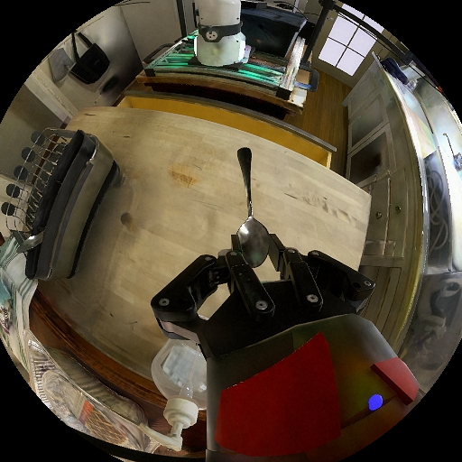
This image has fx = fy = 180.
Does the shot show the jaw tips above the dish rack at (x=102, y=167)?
no
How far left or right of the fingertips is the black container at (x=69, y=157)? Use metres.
left 0.326 metres
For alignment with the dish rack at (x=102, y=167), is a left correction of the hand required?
yes
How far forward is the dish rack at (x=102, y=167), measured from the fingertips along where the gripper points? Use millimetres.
roughly 152 millimetres
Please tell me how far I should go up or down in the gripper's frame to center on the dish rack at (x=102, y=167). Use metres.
up 0.094 metres
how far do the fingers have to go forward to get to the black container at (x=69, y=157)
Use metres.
roughly 0.110 metres
